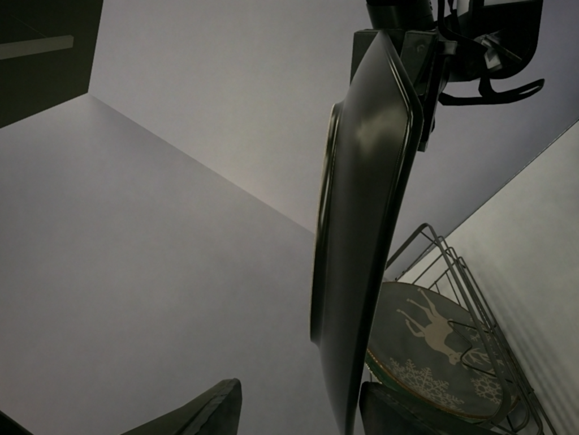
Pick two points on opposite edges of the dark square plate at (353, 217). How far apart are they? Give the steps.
Actual span ≈ 12.2 cm
Edges: (321, 367), (393, 45)
Apparent span = sqrt((393 - 321)^2 + (367 - 45)^2) = 330 px
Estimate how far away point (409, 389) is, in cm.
37.4
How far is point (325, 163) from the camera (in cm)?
13.9
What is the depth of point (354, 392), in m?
0.117
